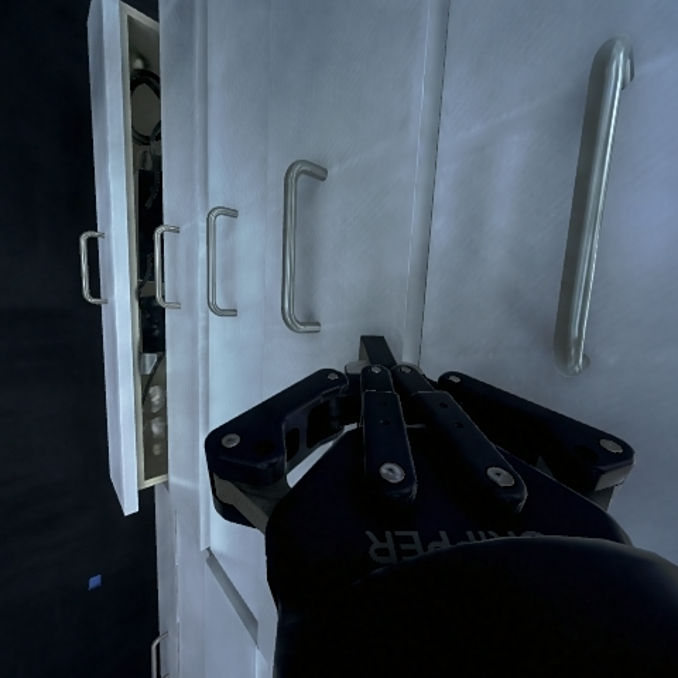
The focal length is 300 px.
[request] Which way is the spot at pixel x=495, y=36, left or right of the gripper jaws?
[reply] Right.
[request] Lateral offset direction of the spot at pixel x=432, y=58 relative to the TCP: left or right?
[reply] Right.
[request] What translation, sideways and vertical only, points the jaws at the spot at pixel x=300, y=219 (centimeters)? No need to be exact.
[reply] 4 centimeters to the left, 7 centimeters up.
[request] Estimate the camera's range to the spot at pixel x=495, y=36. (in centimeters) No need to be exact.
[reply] 13 centimeters.
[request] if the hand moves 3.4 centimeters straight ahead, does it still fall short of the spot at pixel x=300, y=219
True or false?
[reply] True.
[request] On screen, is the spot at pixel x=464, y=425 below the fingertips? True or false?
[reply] True.
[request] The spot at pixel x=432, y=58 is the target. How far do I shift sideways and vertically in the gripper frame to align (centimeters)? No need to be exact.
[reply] 3 centimeters to the right, 14 centimeters up.
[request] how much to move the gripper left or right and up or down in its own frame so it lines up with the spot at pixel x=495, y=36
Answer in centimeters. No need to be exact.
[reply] 5 centimeters to the right, 14 centimeters up.
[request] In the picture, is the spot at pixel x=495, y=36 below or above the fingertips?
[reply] Above.
